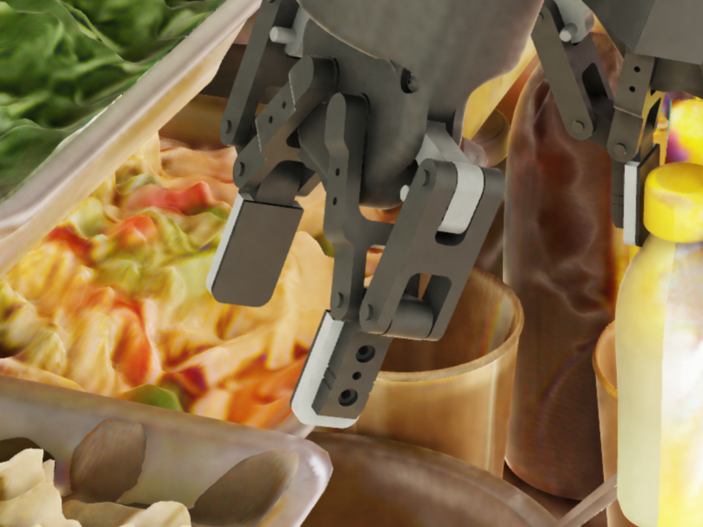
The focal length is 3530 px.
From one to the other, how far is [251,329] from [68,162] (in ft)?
1.202

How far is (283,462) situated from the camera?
1.432 m

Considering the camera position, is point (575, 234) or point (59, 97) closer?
point (59, 97)

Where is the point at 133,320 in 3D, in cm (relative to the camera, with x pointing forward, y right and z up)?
(153.4, -9.5, -2.5)

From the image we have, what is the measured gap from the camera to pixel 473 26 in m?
1.052

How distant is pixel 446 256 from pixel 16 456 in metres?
0.415

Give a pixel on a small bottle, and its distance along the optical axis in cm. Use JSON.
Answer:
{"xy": [665, 404], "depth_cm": 141.0}

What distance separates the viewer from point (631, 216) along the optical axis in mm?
1395

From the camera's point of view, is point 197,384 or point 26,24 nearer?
point 26,24

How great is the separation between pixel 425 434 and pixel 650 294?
39.1cm

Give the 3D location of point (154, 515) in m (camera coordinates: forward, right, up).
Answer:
(1.423, -0.080, -0.102)

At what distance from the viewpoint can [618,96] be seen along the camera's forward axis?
136.5 centimetres

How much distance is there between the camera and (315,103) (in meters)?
1.104

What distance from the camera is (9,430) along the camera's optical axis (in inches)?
58.17

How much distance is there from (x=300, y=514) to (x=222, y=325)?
0.183 meters

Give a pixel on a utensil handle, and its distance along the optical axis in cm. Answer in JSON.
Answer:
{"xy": [586, 512], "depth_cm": 166.8}

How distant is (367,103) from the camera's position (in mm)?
1077

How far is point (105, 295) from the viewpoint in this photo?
5.046ft

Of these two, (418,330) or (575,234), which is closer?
(418,330)
